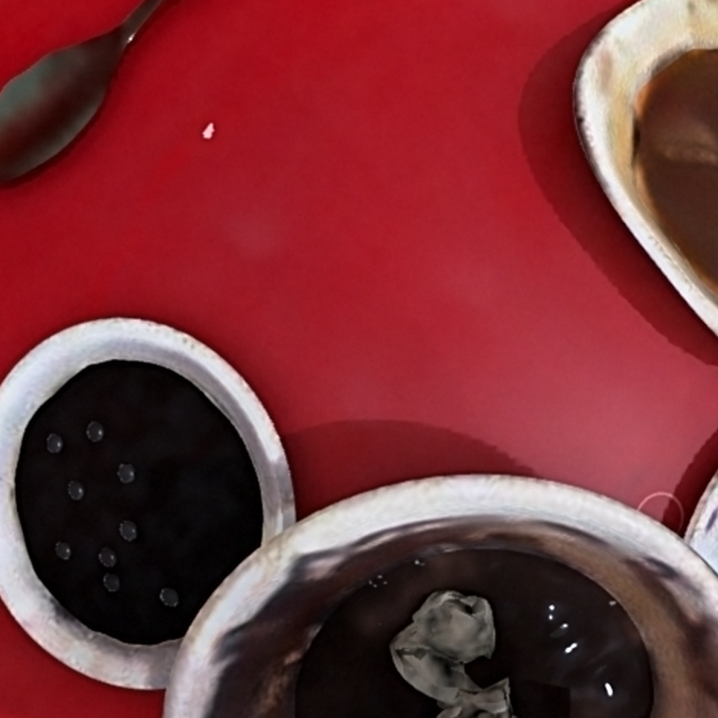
### How far back from the lens is the small white bowl located at column 98, row 518?
(A) 66 millimetres (B) 31 millimetres (C) 293 millimetres (D) 139 millimetres
D

### depth of the white dish located at column 689, row 155
(A) 527 millimetres (B) 334 millimetres (C) 135 millimetres (D) 212 millimetres
C

### Can you tell me whether the spot at pixel column 610, row 569 or the metal spoon located at column 60, row 77 is closer to the camera?
(A) the spot at pixel column 610, row 569 (B) the metal spoon located at column 60, row 77
A

### Which sits in front relative to the camera, the spot at pixel column 602, row 127 or the spot at pixel column 66, row 83?
(A) the spot at pixel column 66, row 83 (B) the spot at pixel column 602, row 127
B

